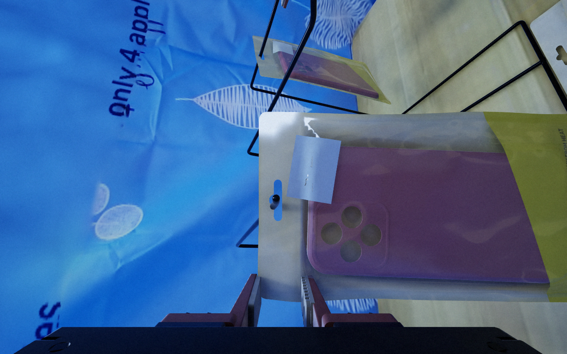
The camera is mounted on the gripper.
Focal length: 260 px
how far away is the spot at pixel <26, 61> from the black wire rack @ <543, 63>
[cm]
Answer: 76.8 centimeters
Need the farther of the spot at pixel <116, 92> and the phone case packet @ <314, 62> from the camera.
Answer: the spot at pixel <116, 92>
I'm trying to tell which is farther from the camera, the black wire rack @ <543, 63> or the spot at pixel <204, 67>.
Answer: the spot at pixel <204, 67>
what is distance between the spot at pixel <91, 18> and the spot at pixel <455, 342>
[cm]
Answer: 70.2 centimeters
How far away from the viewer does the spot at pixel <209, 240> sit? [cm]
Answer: 40.7 centimeters
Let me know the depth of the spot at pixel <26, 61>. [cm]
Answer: 45.5 centimeters
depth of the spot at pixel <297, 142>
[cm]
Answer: 16.2 centimeters
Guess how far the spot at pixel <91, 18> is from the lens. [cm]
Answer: 50.1 centimeters
